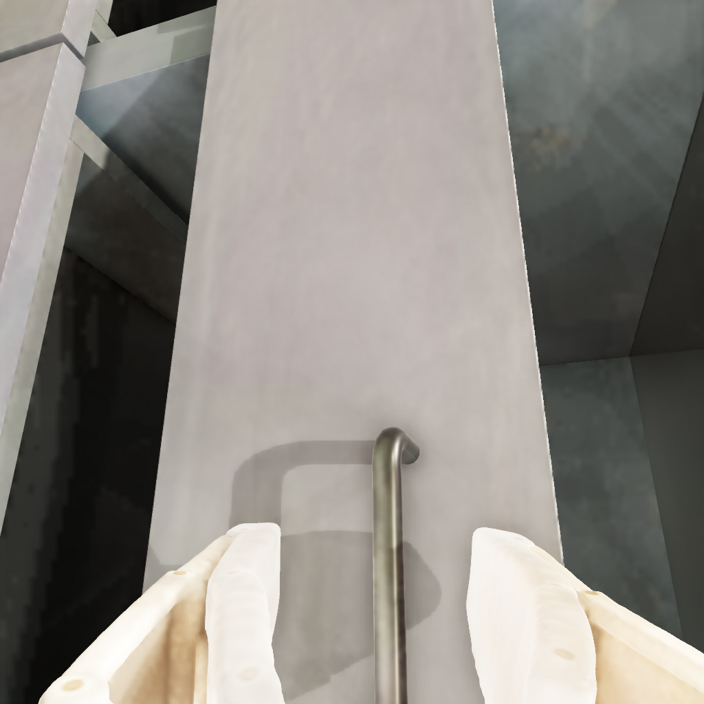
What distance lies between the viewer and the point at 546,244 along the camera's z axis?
50.9 centimetres

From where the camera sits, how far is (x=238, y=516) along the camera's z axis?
0.200 metres

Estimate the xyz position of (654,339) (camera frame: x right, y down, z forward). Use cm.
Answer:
(29.8, -1.2, 58.7)

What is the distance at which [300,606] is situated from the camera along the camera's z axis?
18.3 cm

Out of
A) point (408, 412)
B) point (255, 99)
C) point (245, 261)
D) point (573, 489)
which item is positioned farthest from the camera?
point (573, 489)

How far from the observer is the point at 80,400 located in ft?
1.475

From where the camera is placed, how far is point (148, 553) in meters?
0.206

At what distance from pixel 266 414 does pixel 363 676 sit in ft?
0.291

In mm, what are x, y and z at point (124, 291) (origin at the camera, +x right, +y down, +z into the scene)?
(-197, -53, 514)

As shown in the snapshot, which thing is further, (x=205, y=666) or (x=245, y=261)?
(x=245, y=261)

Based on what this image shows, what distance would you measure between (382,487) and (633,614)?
0.068 m

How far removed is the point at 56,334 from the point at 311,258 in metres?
0.287

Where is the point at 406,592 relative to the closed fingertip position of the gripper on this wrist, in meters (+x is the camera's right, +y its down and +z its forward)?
(0.010, 0.016, 0.014)

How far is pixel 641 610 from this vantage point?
2.115ft

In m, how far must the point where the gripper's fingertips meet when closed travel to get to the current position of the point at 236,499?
0.062

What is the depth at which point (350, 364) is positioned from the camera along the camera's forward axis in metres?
0.208

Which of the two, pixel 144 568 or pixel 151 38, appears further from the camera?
pixel 144 568

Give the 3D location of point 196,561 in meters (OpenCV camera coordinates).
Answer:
(-0.033, 0.044, 0.125)

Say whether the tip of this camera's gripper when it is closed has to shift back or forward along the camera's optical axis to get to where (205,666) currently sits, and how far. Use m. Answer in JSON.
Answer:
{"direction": "back", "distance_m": 0.060}

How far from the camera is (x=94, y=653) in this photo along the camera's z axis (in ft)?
0.276

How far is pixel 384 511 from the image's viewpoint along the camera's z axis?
0.510 feet

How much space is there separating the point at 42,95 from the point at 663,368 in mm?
542

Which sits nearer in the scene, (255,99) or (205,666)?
(205,666)

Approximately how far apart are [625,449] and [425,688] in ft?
2.050

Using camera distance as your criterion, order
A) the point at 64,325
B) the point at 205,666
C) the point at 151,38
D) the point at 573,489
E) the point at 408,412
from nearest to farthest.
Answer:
1. the point at 205,666
2. the point at 408,412
3. the point at 151,38
4. the point at 64,325
5. the point at 573,489

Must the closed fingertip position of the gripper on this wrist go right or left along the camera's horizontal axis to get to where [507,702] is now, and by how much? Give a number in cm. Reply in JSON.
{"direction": "right", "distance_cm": 2.5}

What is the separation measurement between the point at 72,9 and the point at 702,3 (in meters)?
0.350
